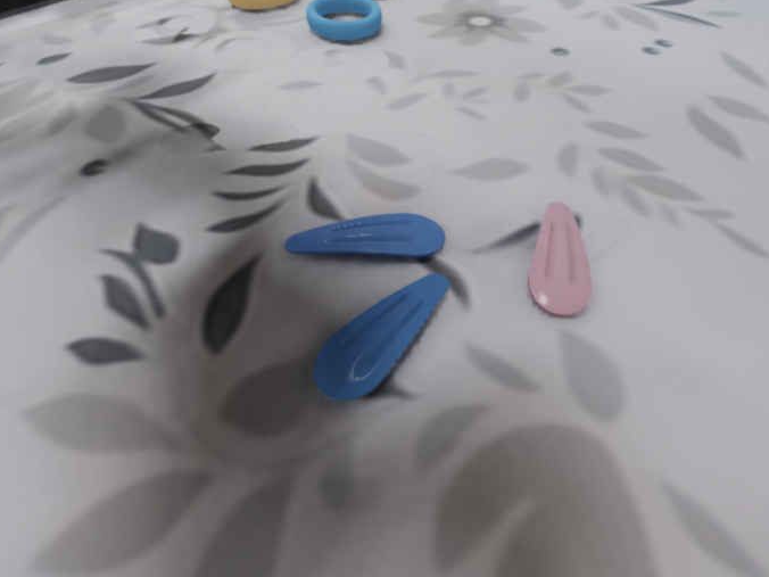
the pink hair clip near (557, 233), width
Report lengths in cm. About 1.5 cm.
